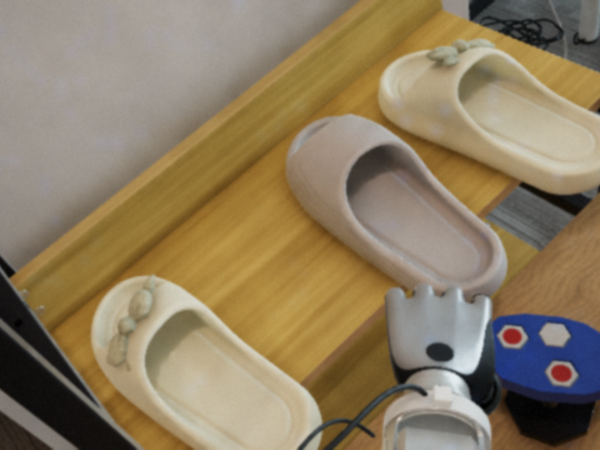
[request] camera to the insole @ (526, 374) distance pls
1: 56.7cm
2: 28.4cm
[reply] 1
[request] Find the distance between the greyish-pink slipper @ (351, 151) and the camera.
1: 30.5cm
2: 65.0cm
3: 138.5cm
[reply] 2
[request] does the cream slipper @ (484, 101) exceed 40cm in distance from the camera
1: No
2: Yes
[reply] 2
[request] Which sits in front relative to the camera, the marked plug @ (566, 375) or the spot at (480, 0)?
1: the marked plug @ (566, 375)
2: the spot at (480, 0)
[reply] 1
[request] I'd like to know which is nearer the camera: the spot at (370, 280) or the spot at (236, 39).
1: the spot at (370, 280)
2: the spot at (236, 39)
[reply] 1
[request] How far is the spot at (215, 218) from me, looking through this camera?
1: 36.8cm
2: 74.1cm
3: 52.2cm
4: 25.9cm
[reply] 2
